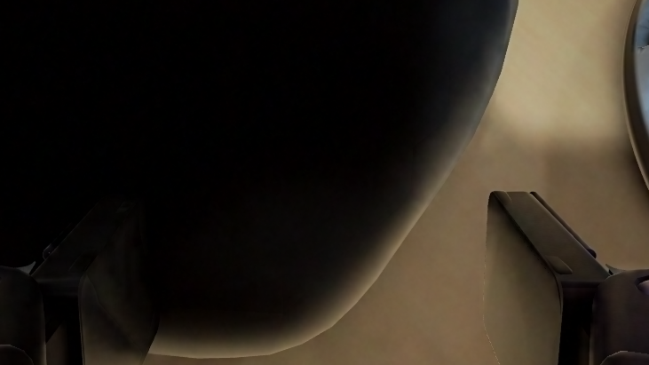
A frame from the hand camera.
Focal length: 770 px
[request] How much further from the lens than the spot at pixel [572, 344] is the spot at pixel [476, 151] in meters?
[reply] 0.16 m.
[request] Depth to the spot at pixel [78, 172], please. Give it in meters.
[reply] 0.11 m.
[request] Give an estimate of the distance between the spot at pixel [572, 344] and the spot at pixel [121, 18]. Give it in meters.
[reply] 0.07 m.
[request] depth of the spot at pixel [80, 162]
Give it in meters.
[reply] 0.11 m.
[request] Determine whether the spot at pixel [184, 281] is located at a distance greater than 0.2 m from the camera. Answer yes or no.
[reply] No.
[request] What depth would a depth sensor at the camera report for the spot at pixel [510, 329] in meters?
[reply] 0.10 m.
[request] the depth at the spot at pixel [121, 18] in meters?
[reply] 0.11 m.
